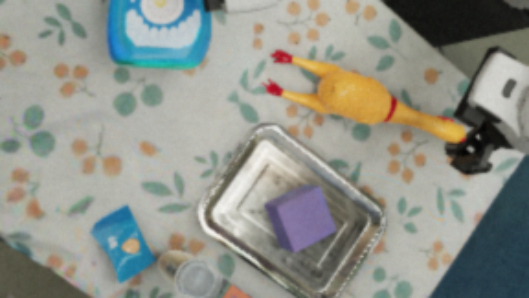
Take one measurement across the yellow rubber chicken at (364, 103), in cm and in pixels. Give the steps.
True span ≈ 6.7 cm
Opposite edges: (359, 122), (372, 78)
Span in the image = √((372 - 359)² + (122 - 78)²) = 46 px
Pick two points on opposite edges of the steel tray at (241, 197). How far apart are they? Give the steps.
True span ≈ 25.3 cm
Opposite edges: (224, 166), (362, 264)
Span in the image = √((362 - 224)² + (264 - 166)²) = 169 px
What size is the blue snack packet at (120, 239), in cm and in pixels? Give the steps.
True span ≈ 9.0 cm
Opposite edges: (106, 214), (140, 272)
Span in the image = √((140 - 106)² + (272 - 214)²) = 67 px
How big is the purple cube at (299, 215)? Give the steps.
True span ≈ 8.1 cm
Opposite edges: (288, 193), (313, 242)
Span in the image = √((313 - 288)² + (242 - 193)²) = 55 px
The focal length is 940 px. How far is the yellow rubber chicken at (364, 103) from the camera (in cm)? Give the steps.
Distance = focal length · true span / span in the image = 940 · 6.7 / 46 = 136.9 cm
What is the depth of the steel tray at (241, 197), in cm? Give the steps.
Distance = focal length · true span / span in the image = 940 · 25.3 / 169 = 140.7 cm
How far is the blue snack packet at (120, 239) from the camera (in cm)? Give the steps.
Distance = focal length · true span / span in the image = 940 · 9.0 / 67 = 126.3 cm
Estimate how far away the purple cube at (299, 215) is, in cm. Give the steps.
Distance = focal length · true span / span in the image = 940 · 8.1 / 55 = 138.4 cm
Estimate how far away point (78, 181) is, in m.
1.258
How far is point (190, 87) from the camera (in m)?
1.310
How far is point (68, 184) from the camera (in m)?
1.253
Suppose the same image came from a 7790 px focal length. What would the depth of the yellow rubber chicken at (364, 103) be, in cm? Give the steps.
Distance = focal length · true span / span in the image = 7790 · 6.7 / 46 = 1134.6 cm
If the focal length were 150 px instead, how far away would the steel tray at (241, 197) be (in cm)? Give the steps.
Distance = focal length · true span / span in the image = 150 · 25.3 / 169 = 22.5 cm
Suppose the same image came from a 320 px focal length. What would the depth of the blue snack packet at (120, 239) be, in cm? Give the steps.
Distance = focal length · true span / span in the image = 320 · 9.0 / 67 = 43.0 cm
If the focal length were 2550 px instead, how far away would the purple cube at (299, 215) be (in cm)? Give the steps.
Distance = focal length · true span / span in the image = 2550 · 8.1 / 55 = 375.5 cm
